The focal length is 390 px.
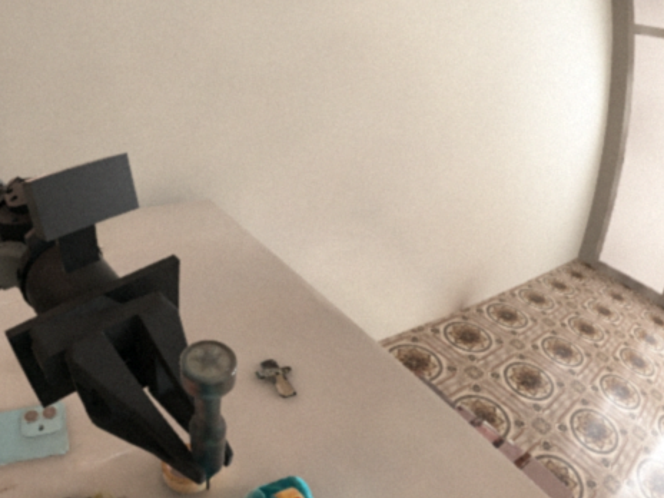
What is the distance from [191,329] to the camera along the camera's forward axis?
1.614 feet

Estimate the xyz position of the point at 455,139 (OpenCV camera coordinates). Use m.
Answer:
(0.550, -0.469, 1.585)

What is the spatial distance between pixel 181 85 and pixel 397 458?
0.974 metres

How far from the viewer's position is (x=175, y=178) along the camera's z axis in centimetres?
99.3

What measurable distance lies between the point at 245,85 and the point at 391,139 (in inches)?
23.36

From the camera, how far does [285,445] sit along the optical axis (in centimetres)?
33.8

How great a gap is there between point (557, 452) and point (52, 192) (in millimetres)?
1665

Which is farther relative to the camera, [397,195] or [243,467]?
[397,195]

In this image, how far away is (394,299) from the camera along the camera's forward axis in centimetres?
173.0

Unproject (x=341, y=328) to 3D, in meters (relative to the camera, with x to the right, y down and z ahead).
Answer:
(0.015, 0.111, 0.538)

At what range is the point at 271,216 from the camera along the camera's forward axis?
1.215 meters

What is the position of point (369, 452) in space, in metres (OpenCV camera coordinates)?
(0.044, 0.197, 0.341)

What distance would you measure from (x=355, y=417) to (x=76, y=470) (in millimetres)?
288

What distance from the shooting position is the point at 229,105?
3.299 feet

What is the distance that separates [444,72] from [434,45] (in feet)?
0.398

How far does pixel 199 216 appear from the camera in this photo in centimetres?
92.2

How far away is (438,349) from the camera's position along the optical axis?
1760 millimetres

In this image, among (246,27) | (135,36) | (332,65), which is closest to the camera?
(135,36)

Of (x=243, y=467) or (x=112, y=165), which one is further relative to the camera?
(x=243, y=467)

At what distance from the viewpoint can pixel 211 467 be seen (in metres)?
0.136

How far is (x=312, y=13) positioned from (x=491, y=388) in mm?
1582

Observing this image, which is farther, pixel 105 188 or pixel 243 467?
pixel 243 467

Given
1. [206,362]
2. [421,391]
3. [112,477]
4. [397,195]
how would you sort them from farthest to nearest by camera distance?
1. [397,195]
2. [421,391]
3. [112,477]
4. [206,362]
